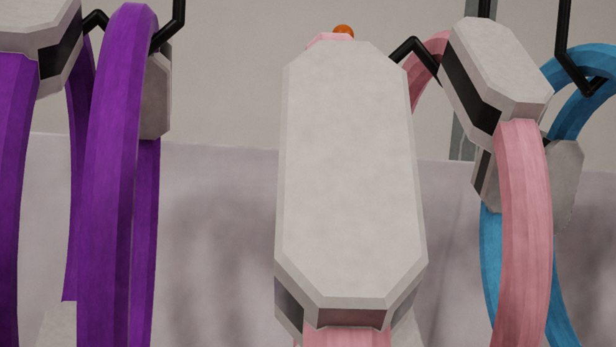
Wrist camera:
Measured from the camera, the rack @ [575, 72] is 45.5 centimetres away.
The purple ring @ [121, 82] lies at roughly 30.2 centimetres from the camera.
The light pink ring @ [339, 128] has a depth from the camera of 18.1 centimetres.
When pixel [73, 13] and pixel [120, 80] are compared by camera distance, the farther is pixel [73, 13].
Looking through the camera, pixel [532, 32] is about 93.0 centimetres away.
